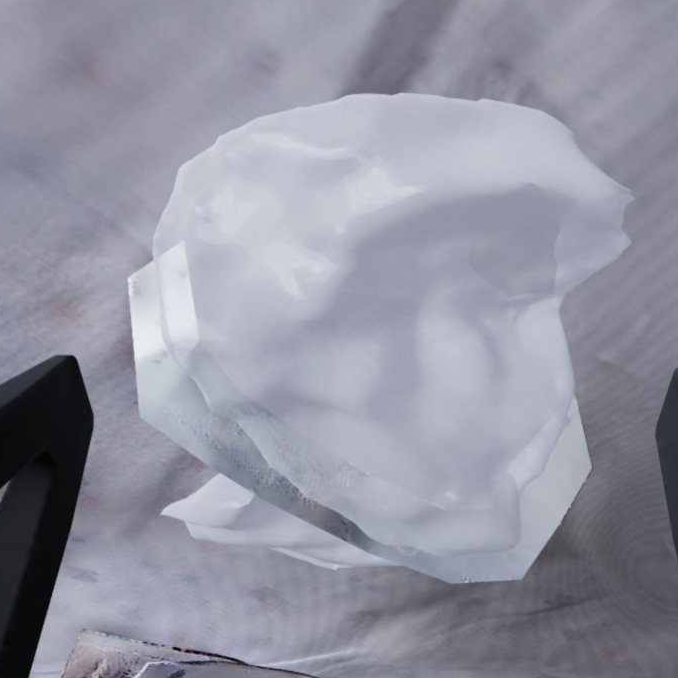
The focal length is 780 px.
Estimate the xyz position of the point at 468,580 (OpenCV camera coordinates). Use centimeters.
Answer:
(2.2, 4.1, 12.9)

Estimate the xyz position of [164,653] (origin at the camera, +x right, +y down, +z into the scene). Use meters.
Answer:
(-0.050, 0.091, 0.227)

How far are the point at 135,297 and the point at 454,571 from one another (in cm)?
6.8

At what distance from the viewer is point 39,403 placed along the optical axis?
0.346 ft

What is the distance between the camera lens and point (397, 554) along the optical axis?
12.9 centimetres

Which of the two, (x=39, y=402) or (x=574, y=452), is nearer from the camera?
(x=39, y=402)

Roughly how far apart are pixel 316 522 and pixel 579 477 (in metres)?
0.045

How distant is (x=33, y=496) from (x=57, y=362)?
19 mm

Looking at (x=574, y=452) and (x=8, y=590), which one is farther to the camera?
(x=574, y=452)

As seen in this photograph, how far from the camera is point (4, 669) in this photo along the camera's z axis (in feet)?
0.328

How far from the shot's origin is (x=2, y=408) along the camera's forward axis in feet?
0.317

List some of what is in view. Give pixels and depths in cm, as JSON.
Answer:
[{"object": "crumpled translucent wrapper", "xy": [332, 253], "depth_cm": 9.9}]

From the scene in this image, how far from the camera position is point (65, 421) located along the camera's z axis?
114 millimetres

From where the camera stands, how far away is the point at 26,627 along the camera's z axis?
0.345 ft

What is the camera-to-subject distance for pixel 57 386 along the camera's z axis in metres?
0.111

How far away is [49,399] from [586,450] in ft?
0.276

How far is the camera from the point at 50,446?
0.109 meters
